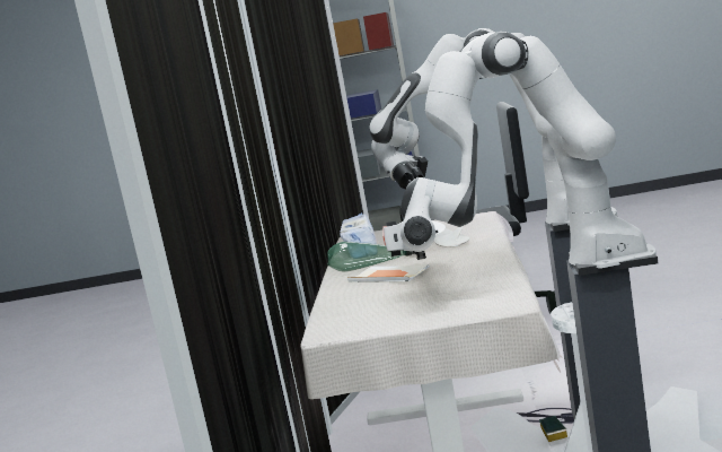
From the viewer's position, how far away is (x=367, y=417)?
322.4 cm

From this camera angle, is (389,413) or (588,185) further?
(389,413)

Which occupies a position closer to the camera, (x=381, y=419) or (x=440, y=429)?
(x=440, y=429)

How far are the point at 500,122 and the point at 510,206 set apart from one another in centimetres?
40.9

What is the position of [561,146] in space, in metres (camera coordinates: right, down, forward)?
(0.525, -0.208, 2.202)

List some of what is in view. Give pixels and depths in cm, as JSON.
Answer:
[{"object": "green spray bottle", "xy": [371, 254], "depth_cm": 264.7}, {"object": "booklet", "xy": [404, 278], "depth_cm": 242.2}]

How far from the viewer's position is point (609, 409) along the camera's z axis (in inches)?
89.96

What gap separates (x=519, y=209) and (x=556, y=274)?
1.260 m

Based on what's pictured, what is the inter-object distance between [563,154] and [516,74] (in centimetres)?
25.8

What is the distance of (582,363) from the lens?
92.71 inches

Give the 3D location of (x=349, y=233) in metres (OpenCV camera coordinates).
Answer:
(-0.039, 0.024, 2.781)

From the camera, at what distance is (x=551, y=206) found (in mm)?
2720

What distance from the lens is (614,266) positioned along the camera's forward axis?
2181 millimetres

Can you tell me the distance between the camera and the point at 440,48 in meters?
2.697

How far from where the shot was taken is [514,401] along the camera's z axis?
3.164m

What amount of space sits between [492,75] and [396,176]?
763mm

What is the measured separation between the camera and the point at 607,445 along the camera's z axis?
2.309 m

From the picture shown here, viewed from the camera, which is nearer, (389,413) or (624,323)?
(624,323)
